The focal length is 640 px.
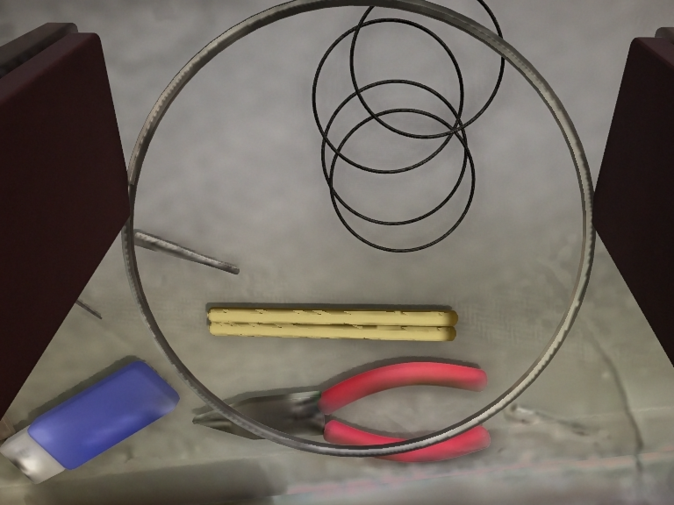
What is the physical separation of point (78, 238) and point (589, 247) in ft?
0.20

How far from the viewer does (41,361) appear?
0.30 meters

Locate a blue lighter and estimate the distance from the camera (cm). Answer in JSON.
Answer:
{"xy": [116, 397], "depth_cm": 29.2}

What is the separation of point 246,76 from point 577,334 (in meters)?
0.18

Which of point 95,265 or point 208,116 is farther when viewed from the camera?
point 208,116

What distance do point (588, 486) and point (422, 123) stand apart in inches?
7.09

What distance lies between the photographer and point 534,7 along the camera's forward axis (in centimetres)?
24.7

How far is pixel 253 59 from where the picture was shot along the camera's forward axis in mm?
256

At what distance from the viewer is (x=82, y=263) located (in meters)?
0.07

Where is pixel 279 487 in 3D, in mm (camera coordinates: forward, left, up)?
(318, 28, -116)

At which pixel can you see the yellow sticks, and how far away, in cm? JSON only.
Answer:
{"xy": [248, 321], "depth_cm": 28.2}

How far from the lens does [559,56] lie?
0.25 metres

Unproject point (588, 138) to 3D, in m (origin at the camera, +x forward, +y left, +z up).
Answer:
(0.262, -0.103, 0.046)

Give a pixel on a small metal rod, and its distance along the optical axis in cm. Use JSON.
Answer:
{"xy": [139, 237], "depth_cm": 27.4}

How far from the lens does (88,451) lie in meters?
0.30

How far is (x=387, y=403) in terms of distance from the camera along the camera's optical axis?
11.87 inches

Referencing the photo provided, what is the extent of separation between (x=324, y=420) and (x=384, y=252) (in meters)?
0.09

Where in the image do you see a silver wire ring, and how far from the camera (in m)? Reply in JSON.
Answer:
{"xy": [390, 448], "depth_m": 0.090}

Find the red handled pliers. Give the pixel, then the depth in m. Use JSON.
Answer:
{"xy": [277, 409], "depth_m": 0.295}

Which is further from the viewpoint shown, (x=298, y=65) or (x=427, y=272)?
(x=427, y=272)

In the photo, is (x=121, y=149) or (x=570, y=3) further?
(x=570, y=3)

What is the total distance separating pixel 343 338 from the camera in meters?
0.29
